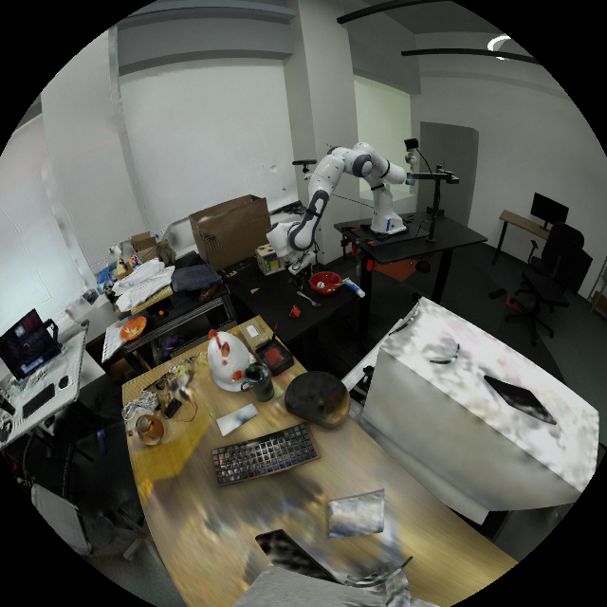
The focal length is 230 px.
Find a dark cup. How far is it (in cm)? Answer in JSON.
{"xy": [260, 374], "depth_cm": 68.7}
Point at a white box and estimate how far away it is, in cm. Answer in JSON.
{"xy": [472, 381], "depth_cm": 39.1}
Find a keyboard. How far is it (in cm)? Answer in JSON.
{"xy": [260, 452], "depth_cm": 57.3}
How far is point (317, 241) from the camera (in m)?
2.586
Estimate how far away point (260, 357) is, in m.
0.833
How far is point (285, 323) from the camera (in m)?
1.061
